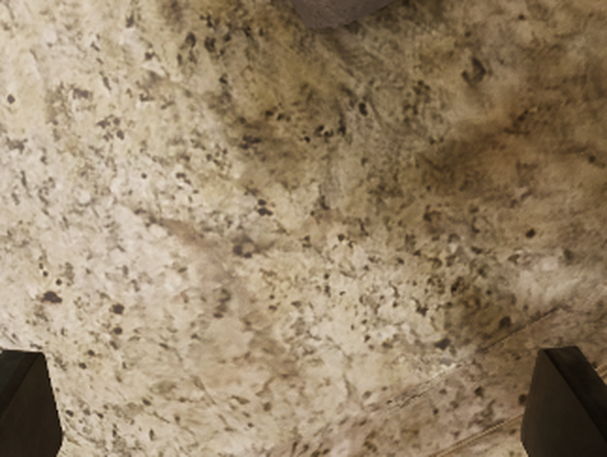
The surface at [369, 454] — depth? 13 inches.
In terms of depth, which comes first from the camera: the surface at [194, 331] or the surface at [170, 34]? The surface at [170, 34].
What's the camera depth reading for the surface at [592, 219]? 13 inches.
Give the 3D distance separating the surface at [311, 108] and the surface at [592, 219]. 7 inches.
Please verify whether the lens is less than 6 inches from the surface at [207, 288]. Nope.
In this image, which is closer: the surface at [311, 108] or the surface at [143, 388]? The surface at [311, 108].
